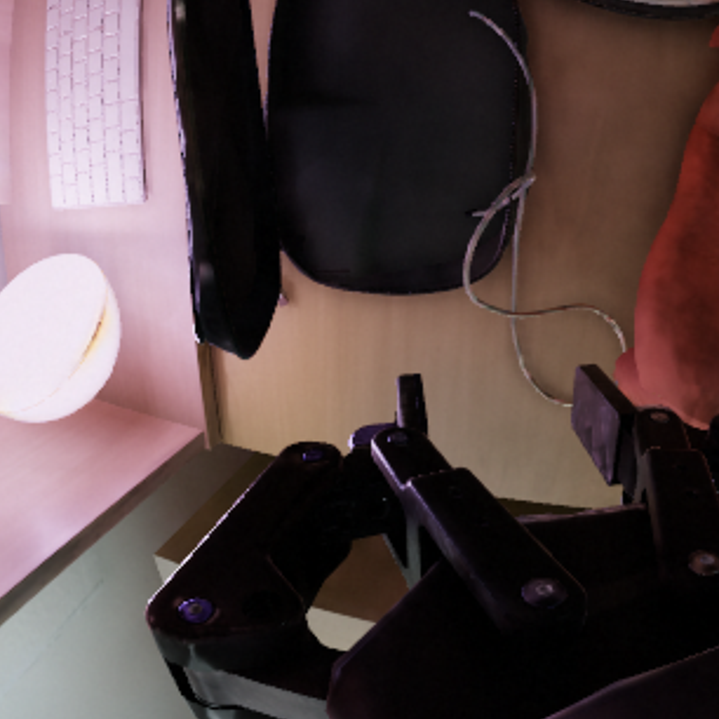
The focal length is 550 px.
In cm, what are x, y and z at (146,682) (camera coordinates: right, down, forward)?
(-39.5, 59.7, 83.9)

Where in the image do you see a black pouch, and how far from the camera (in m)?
(355, 160), 0.340 m

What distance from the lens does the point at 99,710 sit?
2.341ft

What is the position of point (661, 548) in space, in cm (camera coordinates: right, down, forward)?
(4.5, 3.0, 7.2)

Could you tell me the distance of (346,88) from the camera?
32.7 cm

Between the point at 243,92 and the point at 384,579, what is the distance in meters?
0.544

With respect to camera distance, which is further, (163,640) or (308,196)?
(308,196)

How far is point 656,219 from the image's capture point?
29.4cm

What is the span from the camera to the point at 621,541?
82 millimetres

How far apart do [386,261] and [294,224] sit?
0.225 ft

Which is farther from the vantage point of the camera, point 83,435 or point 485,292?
point 83,435

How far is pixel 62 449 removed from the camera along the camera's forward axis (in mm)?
411

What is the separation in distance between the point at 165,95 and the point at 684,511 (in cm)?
40.9

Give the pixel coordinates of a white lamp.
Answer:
(66, 341)

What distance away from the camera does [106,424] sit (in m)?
0.456

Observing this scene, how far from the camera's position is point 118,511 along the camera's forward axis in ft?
1.180

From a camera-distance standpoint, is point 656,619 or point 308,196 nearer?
point 656,619

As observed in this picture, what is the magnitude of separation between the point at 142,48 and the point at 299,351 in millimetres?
269

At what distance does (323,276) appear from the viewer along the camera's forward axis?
1.214 ft
